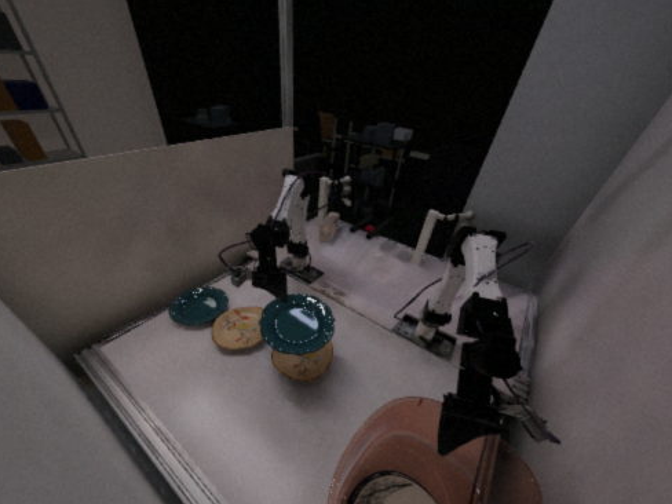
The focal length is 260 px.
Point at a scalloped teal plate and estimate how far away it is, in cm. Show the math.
Position in the image: (300, 332)
Endpoints: (258, 319), (334, 329)
Apparent size = √((334 − 258)² + (329 − 319)²) = 77 px
Real size ≈ 21.1 cm
Distance = focal length × real size ÷ apparent size = 260 × 21.1 ÷ 77 = 71.2 cm
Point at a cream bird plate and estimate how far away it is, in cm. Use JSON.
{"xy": [236, 336], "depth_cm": 92.7}
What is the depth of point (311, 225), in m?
1.617
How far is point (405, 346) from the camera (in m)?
0.955
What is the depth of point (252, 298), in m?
1.097
